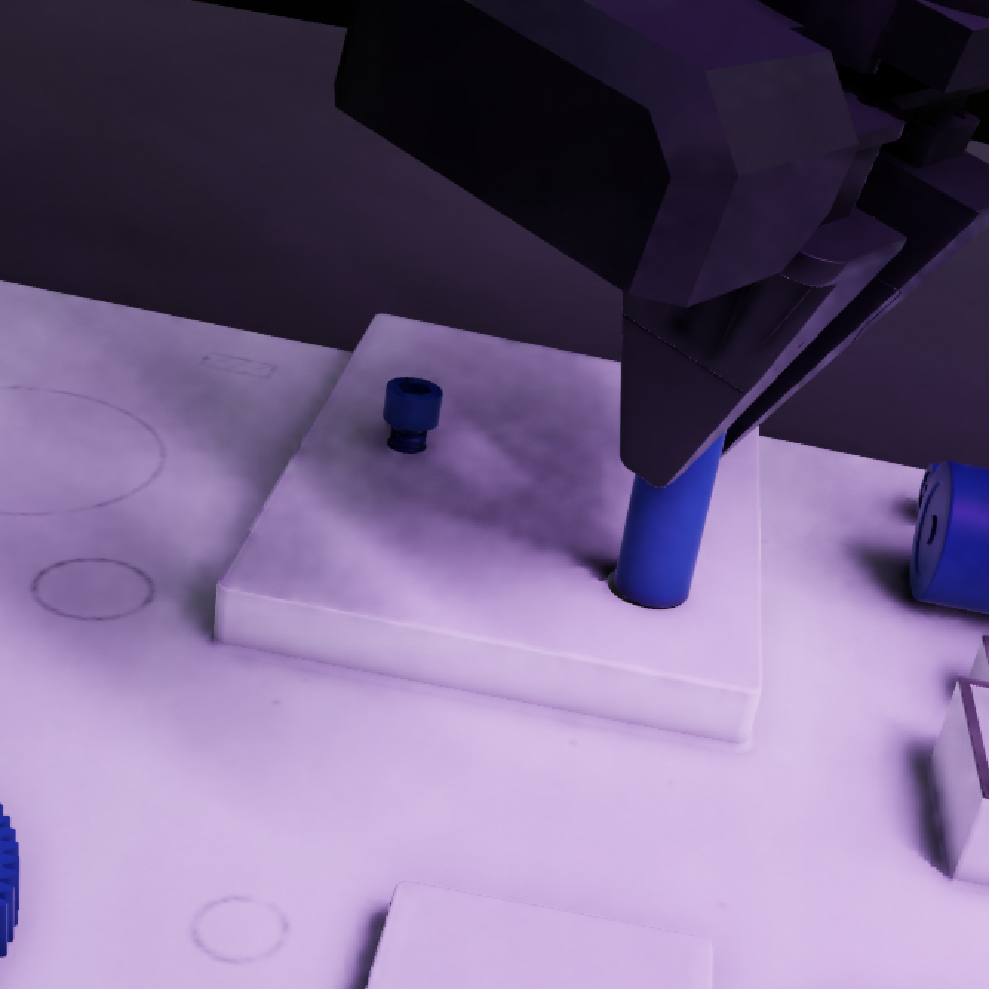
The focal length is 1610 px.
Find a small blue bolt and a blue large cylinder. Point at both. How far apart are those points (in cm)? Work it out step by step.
Small blue bolt: pixel (409, 399), depth: about 35.8 cm
Blue large cylinder: pixel (983, 513), depth: about 36.4 cm
Difference across the image: about 13.1 cm
Depth difference = 36.4 - 35.8 = 0.6 cm
Distance = sqrt(difference across the image^2 + depth difference^2) = sqrt(13.1^2 + 0.6^2) = 13.1 cm
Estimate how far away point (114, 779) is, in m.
0.272
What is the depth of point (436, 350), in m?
0.421
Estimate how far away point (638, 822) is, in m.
0.290
